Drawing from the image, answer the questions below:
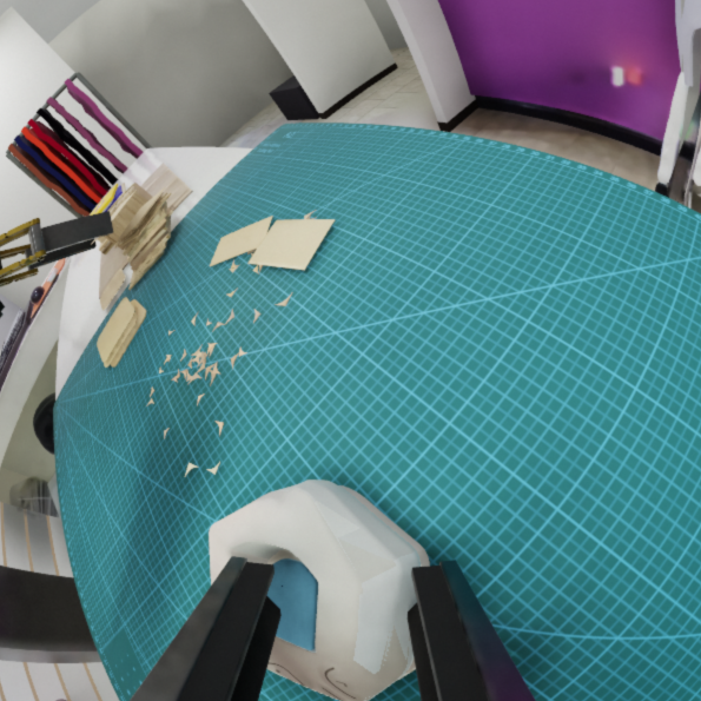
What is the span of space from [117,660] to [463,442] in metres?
0.26

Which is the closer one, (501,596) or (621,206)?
(501,596)

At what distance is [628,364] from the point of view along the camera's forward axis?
97 mm

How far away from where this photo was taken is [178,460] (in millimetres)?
175

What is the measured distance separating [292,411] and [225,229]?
0.19 metres

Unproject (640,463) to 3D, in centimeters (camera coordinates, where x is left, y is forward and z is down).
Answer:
(-9.5, 8.2, 3.7)

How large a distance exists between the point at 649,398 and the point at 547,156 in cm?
14.5

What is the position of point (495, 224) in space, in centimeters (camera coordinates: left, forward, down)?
(-7.0, 15.0, -6.1)

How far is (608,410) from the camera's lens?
0.10 m

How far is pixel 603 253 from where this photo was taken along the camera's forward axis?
11.8cm

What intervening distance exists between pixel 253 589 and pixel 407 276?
0.14 m

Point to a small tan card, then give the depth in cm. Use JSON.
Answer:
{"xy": [246, 238], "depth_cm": 24.0}

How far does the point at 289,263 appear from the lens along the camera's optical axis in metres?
0.20

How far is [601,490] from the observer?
85 millimetres

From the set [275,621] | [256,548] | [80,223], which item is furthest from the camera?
[80,223]

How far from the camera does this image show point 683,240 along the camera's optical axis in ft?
0.33

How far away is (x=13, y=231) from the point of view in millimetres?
170

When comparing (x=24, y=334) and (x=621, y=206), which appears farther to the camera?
(x=24, y=334)
